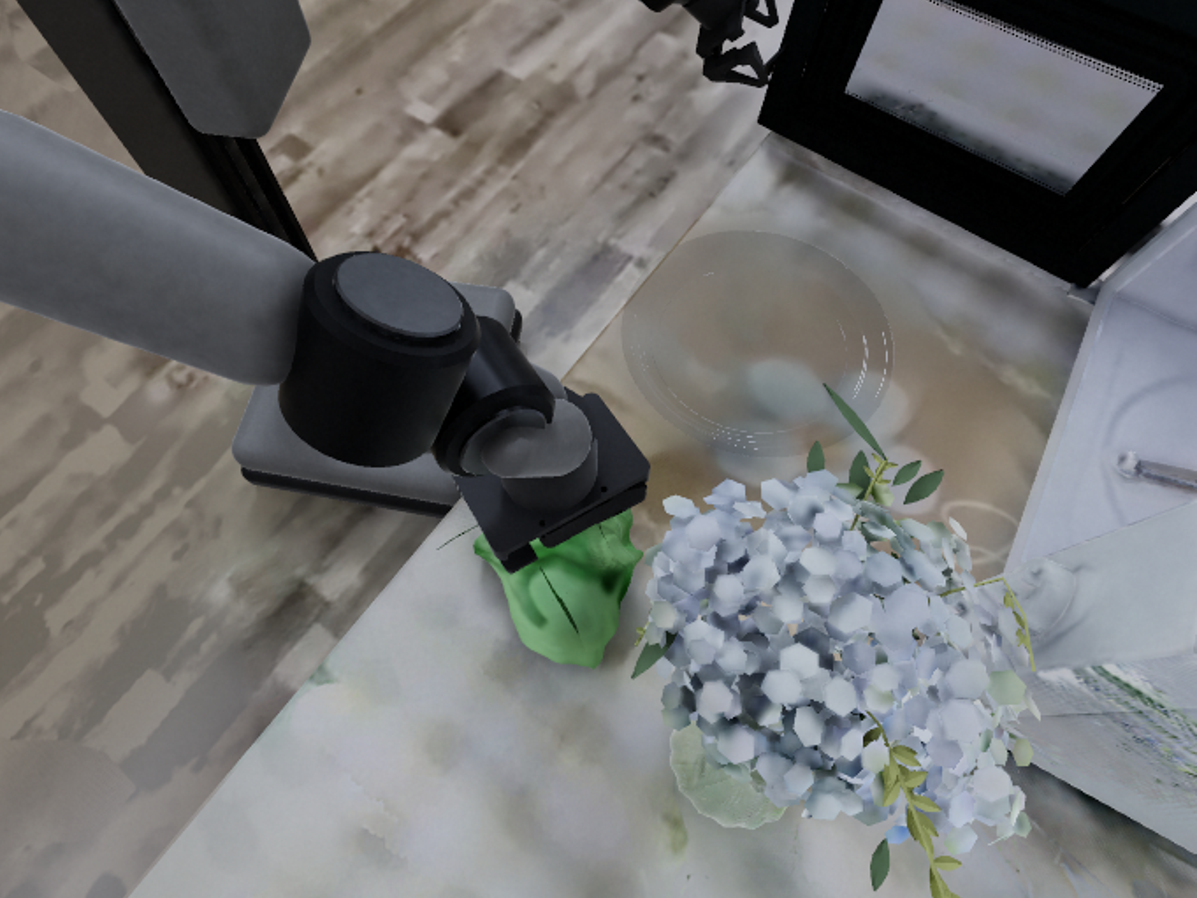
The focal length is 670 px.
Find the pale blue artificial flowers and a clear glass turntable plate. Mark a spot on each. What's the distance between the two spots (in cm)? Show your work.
Pale blue artificial flowers: at (784, 696), depth ≈ 22.9 cm
Clear glass turntable plate: at (695, 320), depth ≈ 64.0 cm
Offset in the image plane ≈ 21.3 cm
Depth offset = 64.0 − 22.9 = 41.1 cm
Distance = √(offset in the image plane² + depth offset²) = √(21.3² + 41.1²) = 46.3 cm
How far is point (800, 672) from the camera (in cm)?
23.2
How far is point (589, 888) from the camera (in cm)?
46.4
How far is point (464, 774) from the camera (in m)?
0.497
